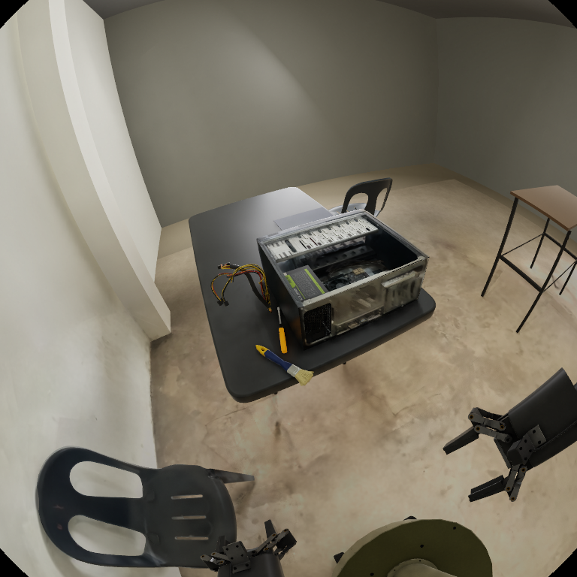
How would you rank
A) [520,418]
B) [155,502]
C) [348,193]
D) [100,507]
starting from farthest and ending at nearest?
[348,193] → [155,502] → [100,507] → [520,418]

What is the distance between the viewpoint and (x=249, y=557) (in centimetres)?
24.7

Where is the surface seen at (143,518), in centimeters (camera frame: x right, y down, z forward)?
(-52.4, 83.0, 60.6)

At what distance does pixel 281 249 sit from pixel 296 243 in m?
0.054

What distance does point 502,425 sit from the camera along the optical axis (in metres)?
0.229

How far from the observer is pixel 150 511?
64.0 centimetres

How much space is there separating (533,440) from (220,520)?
87.7cm

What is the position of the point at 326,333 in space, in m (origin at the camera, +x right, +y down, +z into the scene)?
(0.105, 0.126, 0.728)

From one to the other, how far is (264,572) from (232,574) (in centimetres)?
4.8

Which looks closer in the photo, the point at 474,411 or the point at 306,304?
the point at 474,411

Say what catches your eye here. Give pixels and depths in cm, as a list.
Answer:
- computer case (354, 291): 65.3 cm
- black plastic chair (146, 513): 62.8 cm

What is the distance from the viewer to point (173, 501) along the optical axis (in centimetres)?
67.5

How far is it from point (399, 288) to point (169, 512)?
1.088 m

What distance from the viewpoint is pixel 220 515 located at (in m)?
0.630

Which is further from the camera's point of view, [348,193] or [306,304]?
[348,193]

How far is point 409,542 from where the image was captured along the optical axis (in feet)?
1.731

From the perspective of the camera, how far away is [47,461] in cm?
42.7

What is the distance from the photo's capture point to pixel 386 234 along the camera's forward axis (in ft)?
2.832
